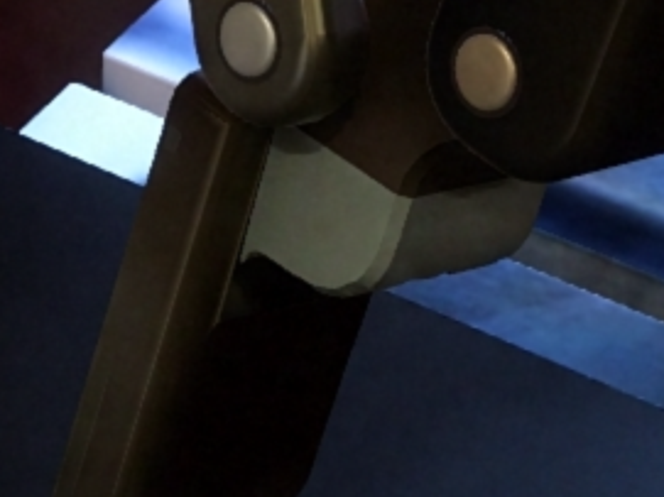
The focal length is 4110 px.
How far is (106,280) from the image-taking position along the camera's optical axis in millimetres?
555

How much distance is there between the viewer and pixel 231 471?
0.972 feet

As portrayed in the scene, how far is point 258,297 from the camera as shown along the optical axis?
11.63 inches

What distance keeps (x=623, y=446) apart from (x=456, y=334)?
0.030 meters

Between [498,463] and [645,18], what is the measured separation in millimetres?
285

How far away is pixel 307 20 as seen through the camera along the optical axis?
10.49 inches

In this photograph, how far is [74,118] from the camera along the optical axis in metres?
1.077

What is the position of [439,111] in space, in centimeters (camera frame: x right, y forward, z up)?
(0.7, 26.1, 0.9)

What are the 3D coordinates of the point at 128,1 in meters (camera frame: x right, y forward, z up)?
(-0.068, 1.369, 0.082)

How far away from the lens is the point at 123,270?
0.934 ft

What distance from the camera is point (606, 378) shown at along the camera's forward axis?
1.011 metres

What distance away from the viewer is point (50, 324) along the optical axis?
1.797ft

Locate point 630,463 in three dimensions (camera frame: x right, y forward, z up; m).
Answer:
(0.039, 0.534, -0.028)

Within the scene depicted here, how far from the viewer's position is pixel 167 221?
0.281 meters
